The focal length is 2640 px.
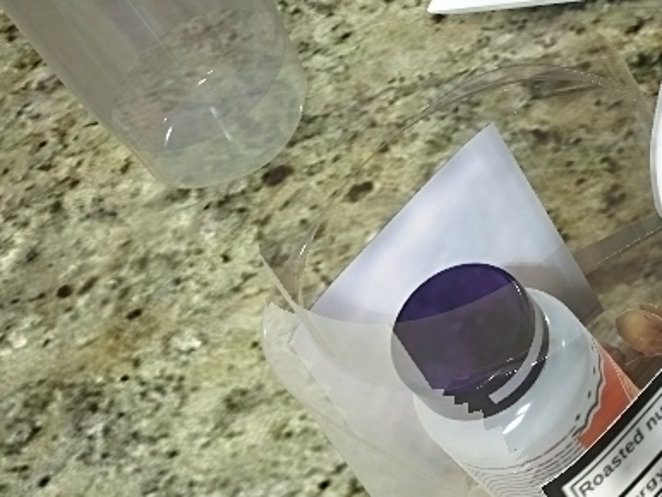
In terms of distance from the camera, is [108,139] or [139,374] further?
[108,139]

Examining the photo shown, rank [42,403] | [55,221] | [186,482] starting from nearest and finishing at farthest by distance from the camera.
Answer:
[186,482] → [42,403] → [55,221]

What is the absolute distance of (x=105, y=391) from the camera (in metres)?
0.950

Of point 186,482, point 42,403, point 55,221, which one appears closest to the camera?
point 186,482

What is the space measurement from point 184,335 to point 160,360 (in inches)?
0.51

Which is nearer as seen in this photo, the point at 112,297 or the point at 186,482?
the point at 186,482

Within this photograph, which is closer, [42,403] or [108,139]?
[42,403]

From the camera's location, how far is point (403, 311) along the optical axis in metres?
0.693

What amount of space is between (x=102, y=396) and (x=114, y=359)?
17mm

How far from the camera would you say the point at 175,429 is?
920 millimetres

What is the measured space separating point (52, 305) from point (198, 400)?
9.8 cm

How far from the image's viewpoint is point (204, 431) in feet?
2.993

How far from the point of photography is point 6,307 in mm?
1008

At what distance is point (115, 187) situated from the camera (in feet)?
3.369

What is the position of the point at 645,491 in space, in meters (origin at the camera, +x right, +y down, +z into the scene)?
(0.081, 0.063, 0.682)

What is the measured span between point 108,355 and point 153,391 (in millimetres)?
32

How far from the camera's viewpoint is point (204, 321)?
95.1 centimetres

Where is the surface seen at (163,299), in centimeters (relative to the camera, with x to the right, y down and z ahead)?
(-6.1, 1.9, 96.9)

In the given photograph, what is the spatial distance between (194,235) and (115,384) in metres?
0.070

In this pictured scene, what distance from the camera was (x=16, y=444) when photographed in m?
0.953

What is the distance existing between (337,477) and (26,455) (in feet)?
0.445

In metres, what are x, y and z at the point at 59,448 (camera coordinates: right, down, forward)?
(-0.097, 0.071, 0.941)

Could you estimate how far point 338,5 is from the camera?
40.92 inches
